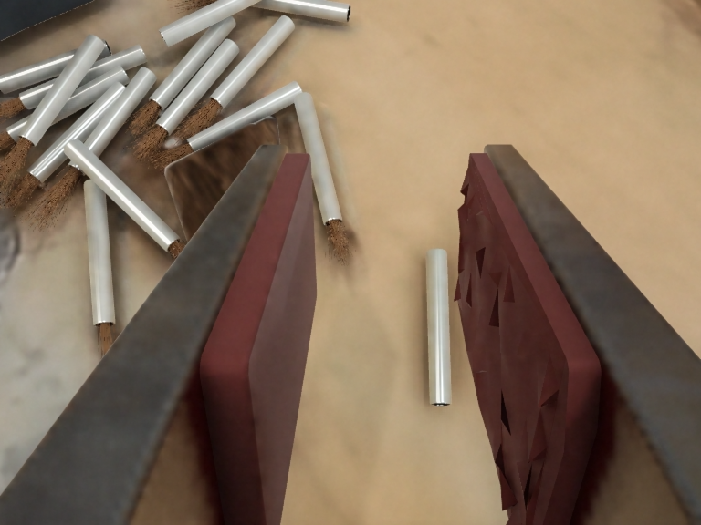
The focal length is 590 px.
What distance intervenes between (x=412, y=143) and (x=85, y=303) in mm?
78

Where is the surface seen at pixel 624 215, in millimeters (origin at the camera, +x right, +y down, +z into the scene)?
(58, -10, 125)

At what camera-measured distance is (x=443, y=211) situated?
126mm

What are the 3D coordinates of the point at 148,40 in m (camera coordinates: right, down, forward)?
(-0.050, -0.055, 0.147)

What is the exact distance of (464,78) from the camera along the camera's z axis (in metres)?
0.139

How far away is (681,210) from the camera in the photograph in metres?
0.125

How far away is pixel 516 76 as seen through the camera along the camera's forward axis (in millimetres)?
139

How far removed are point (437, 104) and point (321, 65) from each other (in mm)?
30

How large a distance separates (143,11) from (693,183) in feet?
0.450

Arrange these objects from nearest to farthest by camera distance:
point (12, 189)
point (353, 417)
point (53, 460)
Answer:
point (53, 460)
point (353, 417)
point (12, 189)

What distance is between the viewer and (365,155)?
0.132 meters

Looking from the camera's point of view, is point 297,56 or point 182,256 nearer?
point 182,256

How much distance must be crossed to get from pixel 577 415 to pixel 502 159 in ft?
0.125

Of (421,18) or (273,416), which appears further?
(421,18)

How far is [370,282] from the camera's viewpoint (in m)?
0.121

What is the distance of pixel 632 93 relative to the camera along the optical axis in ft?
0.445

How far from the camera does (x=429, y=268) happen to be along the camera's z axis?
118 mm
